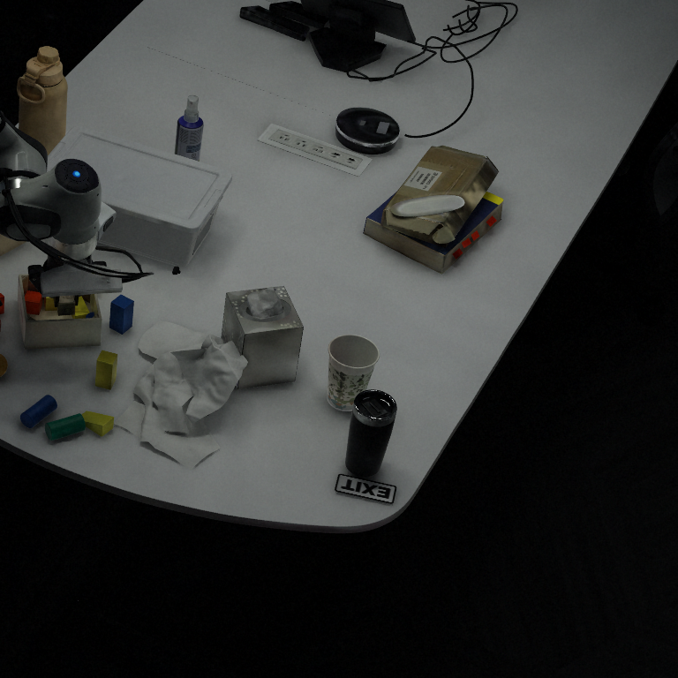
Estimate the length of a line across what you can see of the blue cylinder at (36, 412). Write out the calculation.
Physical size ≈ 6.6 cm
Edges: (23, 423), (54, 399)
Apparent size = √((54 − 23)² + (423 − 399)²) = 39 px
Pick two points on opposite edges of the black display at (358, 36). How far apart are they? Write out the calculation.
Physical size ≈ 24.2 cm
Edges: (308, 36), (414, 36)
Apparent size = 414 − 308 = 106 px
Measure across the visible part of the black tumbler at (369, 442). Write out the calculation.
Physical size ≈ 6.7 cm
Edges: (347, 438), (387, 445)
Apparent size = √((387 − 347)² + (445 − 438)²) = 41 px
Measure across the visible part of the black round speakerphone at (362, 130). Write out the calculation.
Physical size ≈ 13.8 cm
Edges: (335, 130), (399, 130)
Apparent size = 399 − 335 = 64 px
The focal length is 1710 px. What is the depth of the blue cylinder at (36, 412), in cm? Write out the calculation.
Depth = focal length × physical size ÷ apparent size = 1710 × 6.6 ÷ 39 = 289.4 cm
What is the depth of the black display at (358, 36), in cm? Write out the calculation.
Depth = focal length × physical size ÷ apparent size = 1710 × 24.2 ÷ 106 = 390.4 cm
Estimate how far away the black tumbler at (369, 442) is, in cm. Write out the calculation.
Depth = focal length × physical size ÷ apparent size = 1710 × 6.7 ÷ 41 = 279.4 cm
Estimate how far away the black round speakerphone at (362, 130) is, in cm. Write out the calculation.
Depth = focal length × physical size ÷ apparent size = 1710 × 13.8 ÷ 64 = 368.7 cm
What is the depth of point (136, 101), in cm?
361.2
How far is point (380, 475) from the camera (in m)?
2.874
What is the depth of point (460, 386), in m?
3.071
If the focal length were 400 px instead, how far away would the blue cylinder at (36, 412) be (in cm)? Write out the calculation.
Depth = focal length × physical size ÷ apparent size = 400 × 6.6 ÷ 39 = 67.7 cm
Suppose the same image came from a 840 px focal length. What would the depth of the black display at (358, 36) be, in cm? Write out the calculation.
Depth = focal length × physical size ÷ apparent size = 840 × 24.2 ÷ 106 = 191.8 cm
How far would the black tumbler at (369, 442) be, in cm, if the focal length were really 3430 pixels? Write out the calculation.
Depth = focal length × physical size ÷ apparent size = 3430 × 6.7 ÷ 41 = 560.5 cm
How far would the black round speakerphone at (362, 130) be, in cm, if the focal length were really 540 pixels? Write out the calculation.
Depth = focal length × physical size ÷ apparent size = 540 × 13.8 ÷ 64 = 116.4 cm
